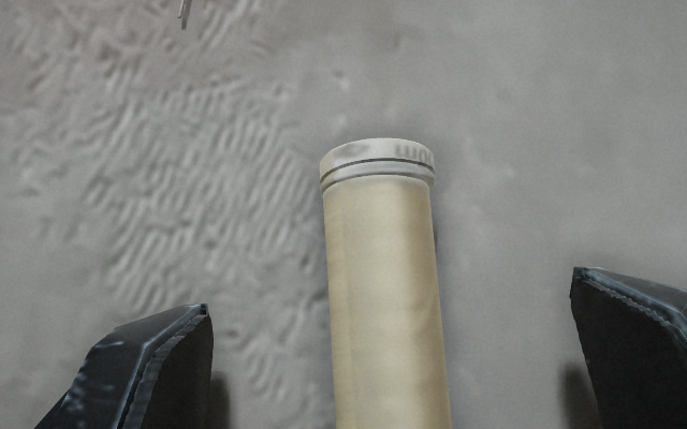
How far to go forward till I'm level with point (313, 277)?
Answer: 1.5 centimeters
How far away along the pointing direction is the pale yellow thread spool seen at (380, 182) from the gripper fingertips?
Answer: 0.5 centimeters
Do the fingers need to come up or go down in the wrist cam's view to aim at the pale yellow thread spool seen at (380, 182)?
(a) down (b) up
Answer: b
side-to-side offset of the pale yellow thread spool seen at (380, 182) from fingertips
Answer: 0.1 centimeters left
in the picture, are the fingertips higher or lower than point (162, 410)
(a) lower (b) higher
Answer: b
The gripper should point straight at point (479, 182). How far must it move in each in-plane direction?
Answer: 1.8 centimeters right; 0.9 centimeters up
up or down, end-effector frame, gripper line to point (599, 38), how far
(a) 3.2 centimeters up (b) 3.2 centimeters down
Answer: a
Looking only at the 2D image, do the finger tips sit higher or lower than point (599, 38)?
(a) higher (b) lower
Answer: b
